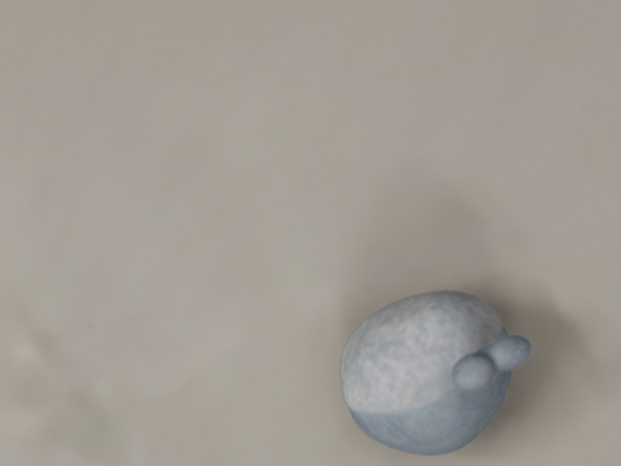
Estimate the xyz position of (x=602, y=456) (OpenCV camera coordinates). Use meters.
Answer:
(0.135, 0.104, 0.580)

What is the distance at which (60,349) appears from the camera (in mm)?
618

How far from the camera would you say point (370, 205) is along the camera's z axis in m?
0.635

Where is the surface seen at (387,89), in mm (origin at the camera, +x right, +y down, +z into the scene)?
(39, -73, 658)

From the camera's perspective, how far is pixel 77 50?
2.230ft

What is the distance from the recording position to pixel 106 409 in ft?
1.985

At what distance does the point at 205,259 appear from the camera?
630 millimetres

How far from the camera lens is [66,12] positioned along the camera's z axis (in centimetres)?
68.9

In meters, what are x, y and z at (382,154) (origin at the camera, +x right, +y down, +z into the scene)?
(0.036, -0.040, 0.645)

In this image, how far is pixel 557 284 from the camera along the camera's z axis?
613 millimetres

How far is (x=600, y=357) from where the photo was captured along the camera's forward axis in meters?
0.598

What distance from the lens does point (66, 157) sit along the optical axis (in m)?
0.657
